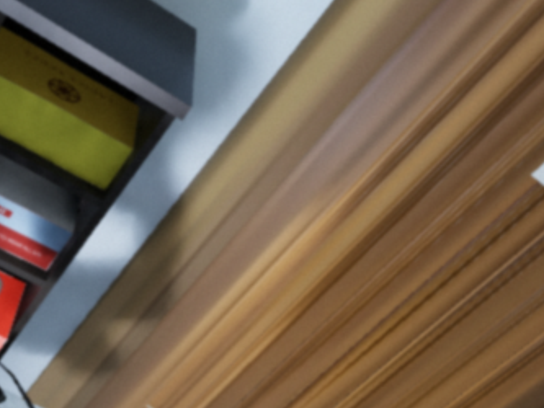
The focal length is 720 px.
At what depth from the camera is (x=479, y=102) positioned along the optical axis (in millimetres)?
1504

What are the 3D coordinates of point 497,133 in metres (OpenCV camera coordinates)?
(0.445, -0.141, 1.521)

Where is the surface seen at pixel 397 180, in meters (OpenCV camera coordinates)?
(0.264, -0.050, 1.596)

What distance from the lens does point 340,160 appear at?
160.3 centimetres

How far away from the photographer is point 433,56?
148.6cm

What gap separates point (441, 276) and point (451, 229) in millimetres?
119

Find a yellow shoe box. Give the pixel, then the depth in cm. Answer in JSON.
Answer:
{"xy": [62, 98], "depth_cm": 119.2}

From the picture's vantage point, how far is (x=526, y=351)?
1697mm

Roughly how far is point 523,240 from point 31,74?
1058 mm

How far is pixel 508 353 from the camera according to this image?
5.581 feet

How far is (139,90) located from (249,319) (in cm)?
85.0

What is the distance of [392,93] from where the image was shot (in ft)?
5.015

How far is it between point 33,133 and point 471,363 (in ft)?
3.700

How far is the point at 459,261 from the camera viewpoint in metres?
1.645

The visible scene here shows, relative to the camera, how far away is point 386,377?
5.899 feet
